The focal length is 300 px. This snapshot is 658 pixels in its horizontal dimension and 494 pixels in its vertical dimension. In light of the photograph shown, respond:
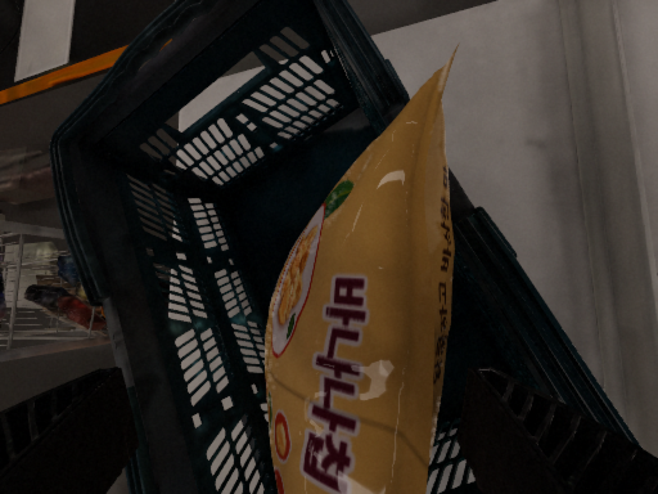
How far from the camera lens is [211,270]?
26.6cm

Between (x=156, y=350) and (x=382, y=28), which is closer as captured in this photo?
(x=156, y=350)

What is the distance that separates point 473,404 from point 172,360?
0.589 ft

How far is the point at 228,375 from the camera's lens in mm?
231

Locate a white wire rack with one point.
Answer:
(100, 340)

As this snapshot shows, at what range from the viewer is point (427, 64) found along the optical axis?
284 millimetres

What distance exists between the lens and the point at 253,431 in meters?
0.217

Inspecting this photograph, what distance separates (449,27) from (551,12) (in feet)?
0.265

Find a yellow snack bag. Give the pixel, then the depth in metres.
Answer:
[364, 243], 0.088 metres

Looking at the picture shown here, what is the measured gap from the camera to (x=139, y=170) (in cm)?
24.8

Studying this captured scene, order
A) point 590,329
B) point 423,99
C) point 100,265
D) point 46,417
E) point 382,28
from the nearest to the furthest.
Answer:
point 46,417
point 423,99
point 100,265
point 590,329
point 382,28

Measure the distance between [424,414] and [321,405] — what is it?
3.5 cm

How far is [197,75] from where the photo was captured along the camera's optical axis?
0.197m

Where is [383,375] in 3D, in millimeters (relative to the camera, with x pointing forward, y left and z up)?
(81, -15, -35)

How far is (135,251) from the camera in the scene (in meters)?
0.206

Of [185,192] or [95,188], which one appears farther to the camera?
[185,192]

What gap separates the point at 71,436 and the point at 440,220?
0.349 feet

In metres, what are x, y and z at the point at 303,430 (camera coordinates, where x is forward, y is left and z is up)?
(0.093, 0.008, -0.057)

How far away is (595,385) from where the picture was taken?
0.286 feet

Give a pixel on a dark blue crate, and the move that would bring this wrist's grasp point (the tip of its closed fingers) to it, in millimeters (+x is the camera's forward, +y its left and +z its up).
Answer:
(90, 157), offset (111, 157, 100)
